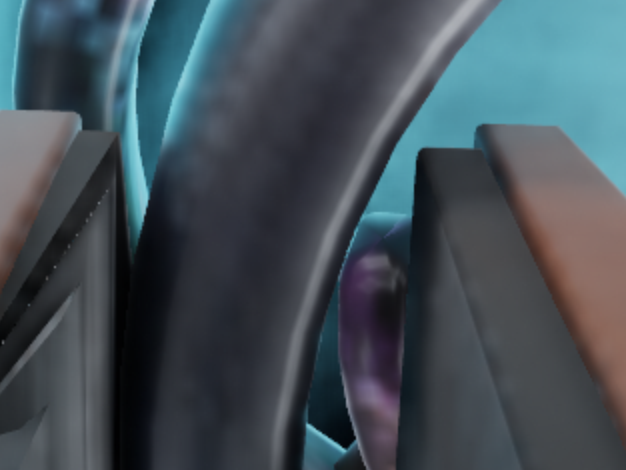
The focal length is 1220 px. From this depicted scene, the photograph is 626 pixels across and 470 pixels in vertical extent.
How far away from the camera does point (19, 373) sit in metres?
0.037

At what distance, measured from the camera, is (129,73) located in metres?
0.095

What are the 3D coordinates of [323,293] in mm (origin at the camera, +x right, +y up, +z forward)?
(0, -2, 53)

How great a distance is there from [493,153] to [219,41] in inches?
0.58

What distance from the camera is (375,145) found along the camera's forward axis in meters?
0.050

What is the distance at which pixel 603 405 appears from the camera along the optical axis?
3.8 centimetres

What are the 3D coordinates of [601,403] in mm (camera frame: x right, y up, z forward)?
(9, -5, 38)

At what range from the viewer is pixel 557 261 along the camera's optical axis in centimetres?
4.5

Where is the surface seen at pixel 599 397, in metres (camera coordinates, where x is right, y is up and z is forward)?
(0.009, -0.005, 0.038)

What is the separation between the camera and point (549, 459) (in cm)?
3.5

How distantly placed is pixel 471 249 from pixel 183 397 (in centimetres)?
1.4

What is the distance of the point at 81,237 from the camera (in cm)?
4.6

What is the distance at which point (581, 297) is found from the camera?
0.043 meters

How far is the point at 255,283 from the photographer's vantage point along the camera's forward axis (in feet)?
0.169
